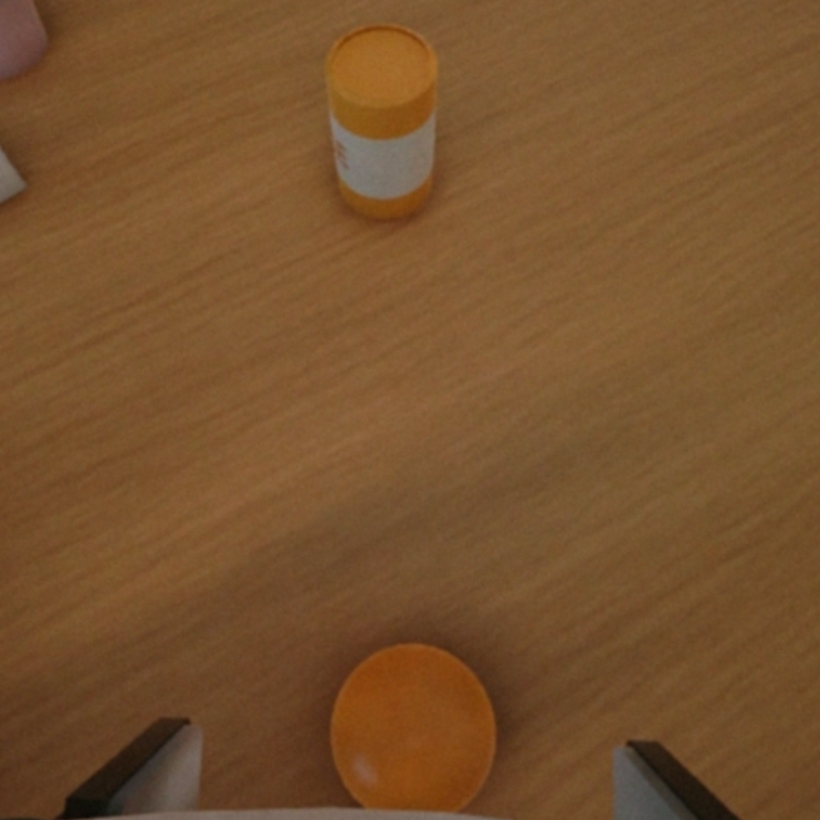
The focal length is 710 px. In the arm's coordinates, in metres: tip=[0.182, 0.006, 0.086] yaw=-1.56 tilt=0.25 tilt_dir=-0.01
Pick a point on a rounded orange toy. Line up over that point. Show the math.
Rounded orange toy: pixel (400, 753)
Going straight down, the gripper lands at: (404, 770)
Error right in the image: about -0.001 m
Error up in the image: about 0.004 m
Image right, in the arm's axes = (cos(yaw), sin(yaw)) = (cos(-1.56), sin(-1.56)) = (0.011, -1.000)
Image up, in the arm's axes = (-sin(yaw), cos(yaw)) = (1.000, 0.011)
Move = error right * image right + error up * image up = -0.001 * (0.011, -1.000) + 0.004 * (1.000, 0.011) = (0.004, 0.001) m
Target = tip + move = (0.182, 0.006) + (0.004, 0.001) = (0.186, 0.007) m
Length of the move = sqrt(0.004^2 + 0.001^2) = 0.004 m
Lined up to begin with (within 0.02 m)? 0.004 < 0.02, so yes
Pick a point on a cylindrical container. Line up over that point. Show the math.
Cylindrical container: pixel (375, 77)
Going straight down, the gripper lands at: (404, 770)
Error right in the image: about -0.017 m
Error up in the image: about 0.230 m
Image right, in the arm's axes = (cos(yaw), sin(yaw)) = (cos(-1.56), sin(-1.56)) = (0.011, -1.000)
Image up, in the arm's axes = (-sin(yaw), cos(yaw)) = (1.000, 0.011)
Move = error right * image right + error up * image up = -0.017 * (0.011, -1.000) + 0.230 * (1.000, 0.011) = (0.230, 0.020) m
Target = tip + move = (0.182, 0.006) + (0.230, 0.020) = (0.412, 0.026) m
Length of the move = sqrt(0.230^2 + 0.020^2) = 0.231 m
Lined up to begin with (within 0.02 m)? 0.231 >= 0.02, so no
